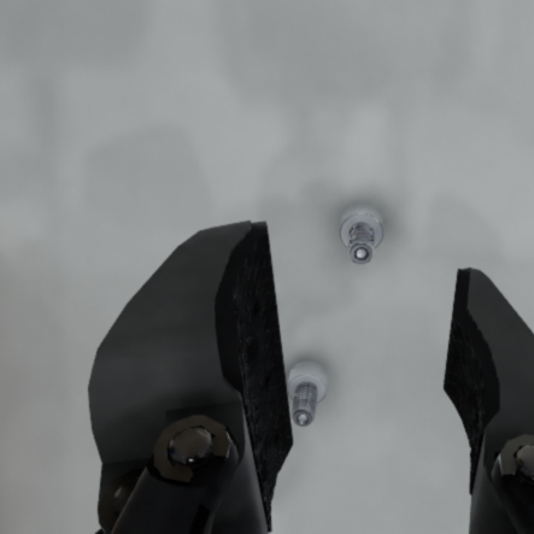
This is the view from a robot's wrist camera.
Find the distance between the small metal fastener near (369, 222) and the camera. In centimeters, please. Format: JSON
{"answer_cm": 18.4}
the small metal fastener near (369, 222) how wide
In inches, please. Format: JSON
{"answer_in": 0.5}
